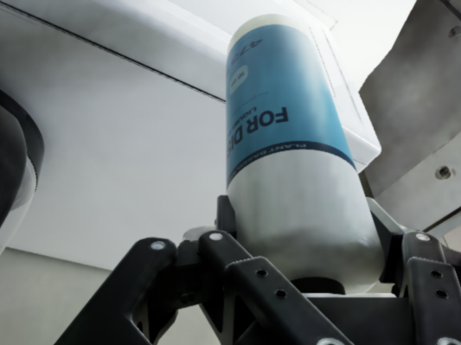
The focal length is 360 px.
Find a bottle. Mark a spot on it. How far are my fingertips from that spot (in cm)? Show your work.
Where the fingertips would meet: pixel (290, 211), depth ≈ 17.4 cm
Bottle: pixel (302, 169), depth ≈ 13.9 cm
Ahead = object depth - fingertip depth = 13.9 - 17.4 = -3.5 cm
Right of the fingertips ≈ 0.0 cm
Down from the fingertips ≈ -2.0 cm
Total distance = √(ahead² + right² + down²) = √((-3.5)² + 0.0² + (-2.0)²) = 4.0 cm
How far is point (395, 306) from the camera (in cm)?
9.5
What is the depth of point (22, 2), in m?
0.267
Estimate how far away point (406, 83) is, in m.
1.097
